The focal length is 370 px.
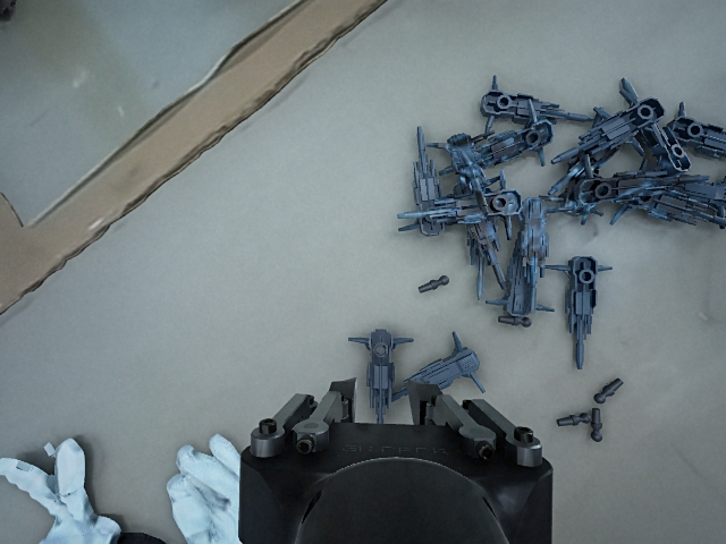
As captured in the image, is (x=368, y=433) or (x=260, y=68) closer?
(x=368, y=433)

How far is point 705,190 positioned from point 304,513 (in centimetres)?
31.9

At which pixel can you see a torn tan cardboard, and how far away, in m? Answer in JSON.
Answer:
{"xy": [239, 92], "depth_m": 0.271}

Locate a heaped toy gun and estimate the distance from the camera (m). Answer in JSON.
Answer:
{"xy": [669, 203], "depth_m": 0.245}

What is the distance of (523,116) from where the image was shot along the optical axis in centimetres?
26.1

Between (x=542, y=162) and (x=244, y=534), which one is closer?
(x=244, y=534)

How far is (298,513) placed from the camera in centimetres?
8.9

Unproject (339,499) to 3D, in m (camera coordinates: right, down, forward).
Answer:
(-0.005, 0.046, 0.075)

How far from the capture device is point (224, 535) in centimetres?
26.1

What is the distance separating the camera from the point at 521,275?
254mm

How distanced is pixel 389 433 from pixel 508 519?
0.146 feet

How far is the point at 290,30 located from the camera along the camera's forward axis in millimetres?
270

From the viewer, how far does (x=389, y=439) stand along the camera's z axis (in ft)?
0.399

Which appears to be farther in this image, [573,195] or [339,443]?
[573,195]

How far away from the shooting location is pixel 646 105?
23.3 centimetres

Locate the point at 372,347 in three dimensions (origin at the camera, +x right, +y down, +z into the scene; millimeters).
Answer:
(7, 54, 261)

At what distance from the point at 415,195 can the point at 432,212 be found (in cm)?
2.7

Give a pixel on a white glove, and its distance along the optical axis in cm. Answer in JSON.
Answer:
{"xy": [70, 467], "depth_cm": 25.8}

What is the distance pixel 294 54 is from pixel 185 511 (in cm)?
34.2

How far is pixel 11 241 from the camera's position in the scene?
0.275 meters
